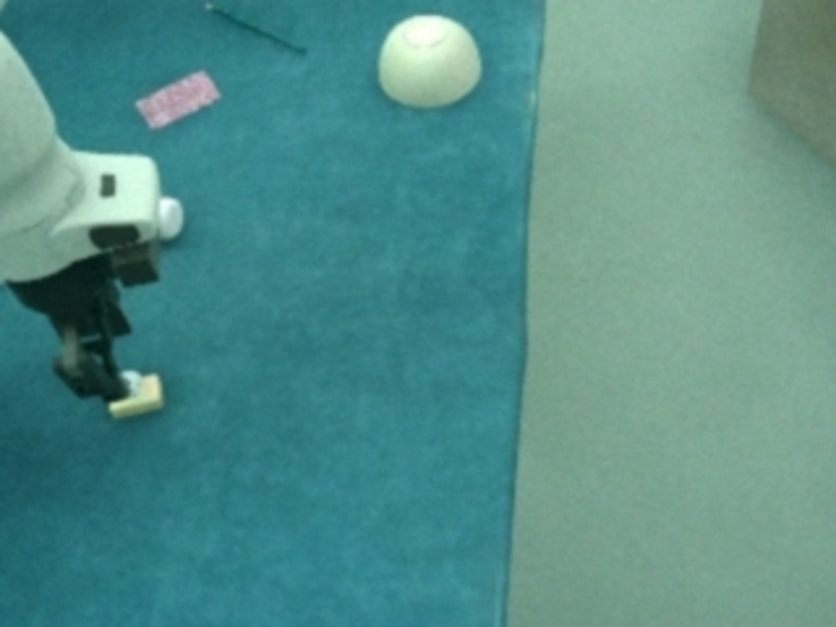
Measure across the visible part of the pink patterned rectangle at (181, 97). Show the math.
Real span: about 8.3 cm
Edges: (144, 116), (212, 83)
Span in pixels = sqrt((212 - 144)^2 + (116 - 83)^2) = 76 px
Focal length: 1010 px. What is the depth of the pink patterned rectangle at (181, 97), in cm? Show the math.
Distance from the camera = focal length * real span / span in pixels = 1010 * 8.3 / 76 = 110.3 cm
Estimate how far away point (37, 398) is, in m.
0.882
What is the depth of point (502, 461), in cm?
78.5
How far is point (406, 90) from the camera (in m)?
1.059
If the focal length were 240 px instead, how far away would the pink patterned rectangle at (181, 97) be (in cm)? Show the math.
Distance from the camera = focal length * real span / span in pixels = 240 * 8.3 / 76 = 26.2 cm
